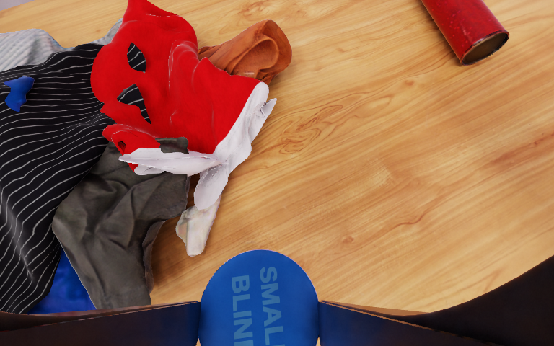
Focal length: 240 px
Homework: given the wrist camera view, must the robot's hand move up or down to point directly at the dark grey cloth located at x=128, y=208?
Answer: up
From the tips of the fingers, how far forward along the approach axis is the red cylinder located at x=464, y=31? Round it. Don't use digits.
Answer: nineteen centimetres
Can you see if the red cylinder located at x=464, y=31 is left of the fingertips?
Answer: nope
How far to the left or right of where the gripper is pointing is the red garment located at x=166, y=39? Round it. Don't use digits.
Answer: left: ten centimetres
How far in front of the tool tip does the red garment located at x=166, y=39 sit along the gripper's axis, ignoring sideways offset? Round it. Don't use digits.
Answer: eighteen centimetres
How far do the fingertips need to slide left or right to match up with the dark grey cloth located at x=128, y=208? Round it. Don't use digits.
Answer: left: nine centimetres
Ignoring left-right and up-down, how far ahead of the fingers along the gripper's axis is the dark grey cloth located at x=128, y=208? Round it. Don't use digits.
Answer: six centimetres
